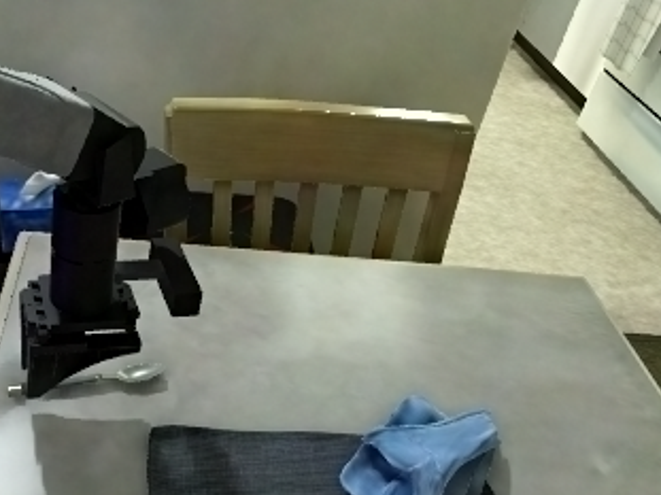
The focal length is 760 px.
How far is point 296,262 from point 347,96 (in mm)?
908

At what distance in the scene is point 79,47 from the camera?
1654 millimetres

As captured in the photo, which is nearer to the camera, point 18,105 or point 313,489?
point 18,105

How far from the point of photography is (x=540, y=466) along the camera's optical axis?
80.2 centimetres

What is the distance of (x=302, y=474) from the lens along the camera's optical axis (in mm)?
712

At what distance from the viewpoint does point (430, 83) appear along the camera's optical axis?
1.863 metres

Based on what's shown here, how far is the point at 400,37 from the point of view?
178.6cm

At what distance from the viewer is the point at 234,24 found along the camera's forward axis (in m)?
1.696

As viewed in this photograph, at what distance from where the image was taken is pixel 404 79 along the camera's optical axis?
184.5cm

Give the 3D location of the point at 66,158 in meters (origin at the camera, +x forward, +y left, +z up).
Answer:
(0.526, 0.188, 0.065)

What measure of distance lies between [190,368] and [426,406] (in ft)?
0.804

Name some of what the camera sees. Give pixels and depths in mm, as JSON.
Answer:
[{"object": "chair", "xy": [215, 126], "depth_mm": 1032}, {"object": "blue cloth", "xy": [421, 474], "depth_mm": 676}]

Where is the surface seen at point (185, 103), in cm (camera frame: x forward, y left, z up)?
(102.2, 19.6, 19.2)

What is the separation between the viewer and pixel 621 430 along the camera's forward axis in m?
0.876

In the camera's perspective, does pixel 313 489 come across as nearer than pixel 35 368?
No

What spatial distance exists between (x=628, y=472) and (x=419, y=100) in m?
1.201

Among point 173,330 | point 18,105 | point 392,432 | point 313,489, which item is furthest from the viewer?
point 173,330

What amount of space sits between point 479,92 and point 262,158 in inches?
37.62
